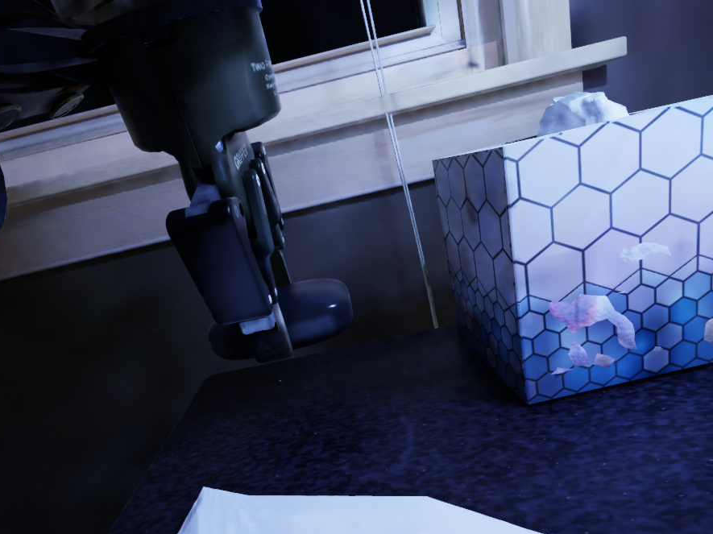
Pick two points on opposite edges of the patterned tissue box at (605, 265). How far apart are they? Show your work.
Actual size ≈ 15.0 cm
Edges: (580, 91), (623, 382)
Size in the image = √((623 − 580)² + (382 − 91)²) = 294 px
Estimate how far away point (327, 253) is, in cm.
43.9
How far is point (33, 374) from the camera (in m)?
0.471
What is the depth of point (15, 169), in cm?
45.0
